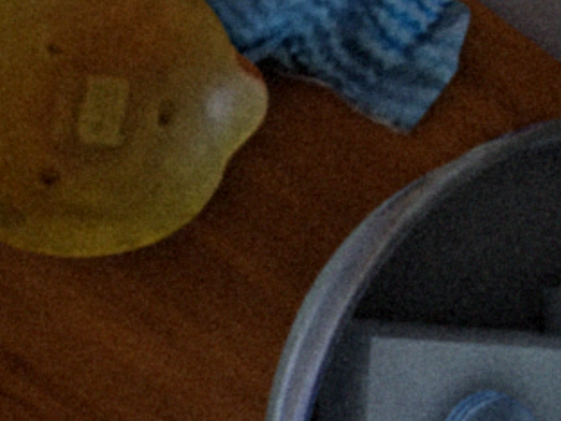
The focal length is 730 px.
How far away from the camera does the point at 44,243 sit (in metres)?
0.411

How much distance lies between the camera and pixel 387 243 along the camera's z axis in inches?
12.28

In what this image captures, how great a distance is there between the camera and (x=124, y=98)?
0.472 m

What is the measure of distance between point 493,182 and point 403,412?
14.8 cm

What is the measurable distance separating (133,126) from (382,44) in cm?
17.9

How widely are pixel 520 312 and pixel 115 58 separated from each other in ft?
0.950

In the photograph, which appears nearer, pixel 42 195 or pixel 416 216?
pixel 416 216

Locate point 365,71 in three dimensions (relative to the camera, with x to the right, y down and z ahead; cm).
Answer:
(5.8, -9.7, 50.3)

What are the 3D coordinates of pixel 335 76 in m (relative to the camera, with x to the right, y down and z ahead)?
(0.037, -0.093, 0.500)

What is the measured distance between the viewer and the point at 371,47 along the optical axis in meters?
0.501

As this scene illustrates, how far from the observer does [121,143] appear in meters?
0.469

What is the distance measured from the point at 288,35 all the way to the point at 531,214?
0.627 feet

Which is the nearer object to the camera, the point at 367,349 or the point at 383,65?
the point at 367,349

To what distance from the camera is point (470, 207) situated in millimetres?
404

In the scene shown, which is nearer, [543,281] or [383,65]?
[543,281]

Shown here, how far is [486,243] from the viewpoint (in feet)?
1.330

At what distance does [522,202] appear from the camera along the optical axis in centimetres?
41.1
